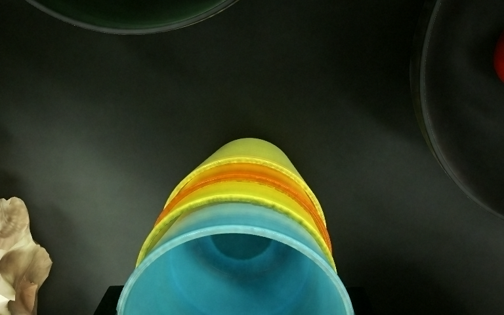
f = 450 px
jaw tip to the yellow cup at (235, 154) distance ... 2.6 inches.
